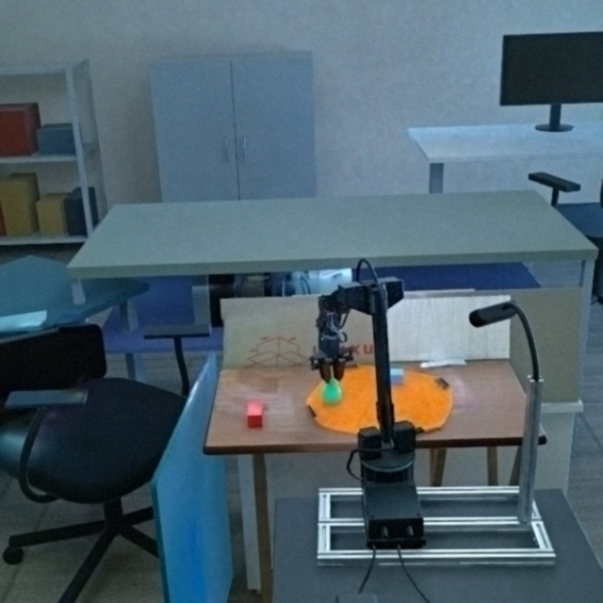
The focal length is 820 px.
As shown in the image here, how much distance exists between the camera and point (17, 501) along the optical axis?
264.3 centimetres

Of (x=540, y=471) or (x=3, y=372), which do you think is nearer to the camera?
(x=540, y=471)

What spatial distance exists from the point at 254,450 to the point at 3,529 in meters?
1.292

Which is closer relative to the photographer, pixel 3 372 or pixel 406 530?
pixel 406 530

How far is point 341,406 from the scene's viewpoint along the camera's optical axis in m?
1.729

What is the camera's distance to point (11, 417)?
7.344ft

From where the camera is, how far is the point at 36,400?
6.454ft

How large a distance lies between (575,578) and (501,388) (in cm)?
54.3

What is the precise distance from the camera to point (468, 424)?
164.8cm

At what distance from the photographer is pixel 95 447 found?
209.8 centimetres

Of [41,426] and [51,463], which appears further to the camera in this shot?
[41,426]

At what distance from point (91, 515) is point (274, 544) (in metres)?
1.331

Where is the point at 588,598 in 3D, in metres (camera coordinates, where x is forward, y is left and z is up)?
(1.257, -0.437, -0.453)

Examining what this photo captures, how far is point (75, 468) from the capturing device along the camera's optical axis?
6.595 feet

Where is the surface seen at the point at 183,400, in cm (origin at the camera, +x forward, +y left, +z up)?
(231.1, 33.1, -27.8)

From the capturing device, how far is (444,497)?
149.2 centimetres

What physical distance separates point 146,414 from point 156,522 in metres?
0.740
